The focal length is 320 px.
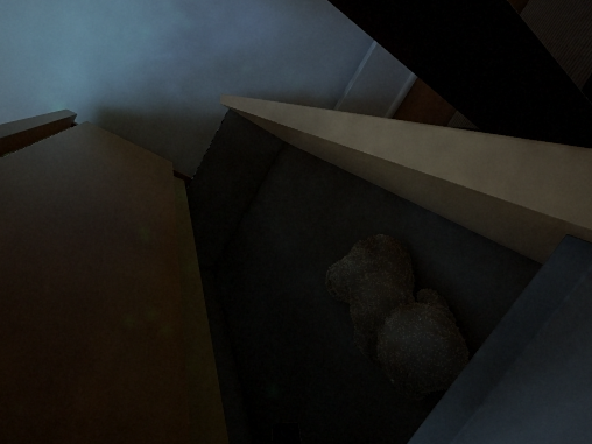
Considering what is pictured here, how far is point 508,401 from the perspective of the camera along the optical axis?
5.24 inches

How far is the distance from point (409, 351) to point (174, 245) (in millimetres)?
268

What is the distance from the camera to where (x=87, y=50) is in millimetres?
673

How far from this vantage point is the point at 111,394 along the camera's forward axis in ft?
0.560

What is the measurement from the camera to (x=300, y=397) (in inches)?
17.24

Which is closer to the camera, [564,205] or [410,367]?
[564,205]

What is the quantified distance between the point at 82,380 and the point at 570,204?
22.9cm

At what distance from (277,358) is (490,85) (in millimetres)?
446

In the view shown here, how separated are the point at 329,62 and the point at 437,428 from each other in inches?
36.13

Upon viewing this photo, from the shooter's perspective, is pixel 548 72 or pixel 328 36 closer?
pixel 548 72

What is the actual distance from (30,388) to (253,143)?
69.4 cm

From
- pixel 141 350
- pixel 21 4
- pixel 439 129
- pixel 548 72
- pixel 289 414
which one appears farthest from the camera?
pixel 21 4

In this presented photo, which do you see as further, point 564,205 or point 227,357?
point 227,357

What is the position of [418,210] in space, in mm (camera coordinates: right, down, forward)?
(145, -16, 397)

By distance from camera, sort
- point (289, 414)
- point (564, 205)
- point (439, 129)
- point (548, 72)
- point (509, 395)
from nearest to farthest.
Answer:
1. point (564, 205)
2. point (509, 395)
3. point (439, 129)
4. point (548, 72)
5. point (289, 414)

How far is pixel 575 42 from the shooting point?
629 mm

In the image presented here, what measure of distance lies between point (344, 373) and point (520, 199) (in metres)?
0.331

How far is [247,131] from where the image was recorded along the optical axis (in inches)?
30.17

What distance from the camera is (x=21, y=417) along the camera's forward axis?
0.137m

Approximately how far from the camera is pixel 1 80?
0.639m

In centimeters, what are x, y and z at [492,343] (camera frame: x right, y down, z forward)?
(7.4, 4.6, 13.2)

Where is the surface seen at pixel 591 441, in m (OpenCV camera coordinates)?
(0.147, 0.109, 0.181)

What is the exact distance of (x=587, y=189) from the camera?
0.106 meters
